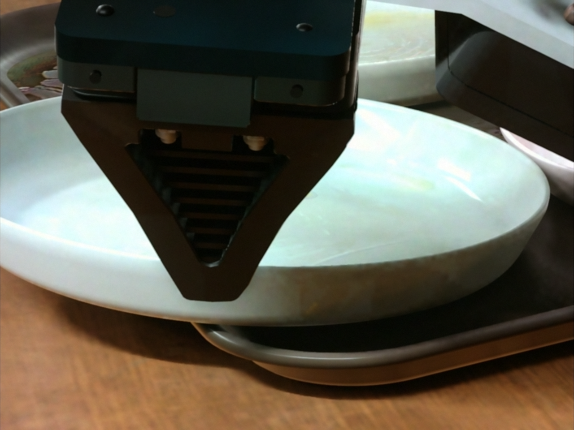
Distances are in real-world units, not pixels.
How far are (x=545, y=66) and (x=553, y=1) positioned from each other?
1.7cm

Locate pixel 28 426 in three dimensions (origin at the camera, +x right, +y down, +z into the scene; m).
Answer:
(-0.070, 0.057, 0.583)

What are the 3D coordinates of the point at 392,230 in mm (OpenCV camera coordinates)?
(32, 5, 666)

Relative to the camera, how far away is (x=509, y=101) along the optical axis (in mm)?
492

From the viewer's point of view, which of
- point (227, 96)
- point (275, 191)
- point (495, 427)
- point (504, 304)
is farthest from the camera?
point (504, 304)

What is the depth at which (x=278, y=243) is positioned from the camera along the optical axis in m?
0.65

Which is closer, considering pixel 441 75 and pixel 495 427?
pixel 441 75

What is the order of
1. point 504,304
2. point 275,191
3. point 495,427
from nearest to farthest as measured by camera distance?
point 275,191
point 495,427
point 504,304

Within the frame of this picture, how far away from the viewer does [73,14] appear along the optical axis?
1.553 feet

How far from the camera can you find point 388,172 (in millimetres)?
722

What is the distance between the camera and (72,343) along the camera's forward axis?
63.2 cm

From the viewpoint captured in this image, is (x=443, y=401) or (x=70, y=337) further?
(x=70, y=337)

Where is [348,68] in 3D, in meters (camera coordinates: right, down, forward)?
(0.013, -0.032, 0.471)

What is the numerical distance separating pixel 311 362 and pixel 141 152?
84mm

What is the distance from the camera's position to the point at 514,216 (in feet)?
2.20

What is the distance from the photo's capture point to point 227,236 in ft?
1.78

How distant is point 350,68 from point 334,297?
10.6 centimetres

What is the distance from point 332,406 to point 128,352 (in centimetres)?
7.4

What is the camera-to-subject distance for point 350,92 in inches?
19.39

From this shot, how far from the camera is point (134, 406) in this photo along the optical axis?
1.930 feet

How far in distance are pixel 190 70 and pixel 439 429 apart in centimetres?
13.9

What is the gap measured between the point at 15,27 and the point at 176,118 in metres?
0.45
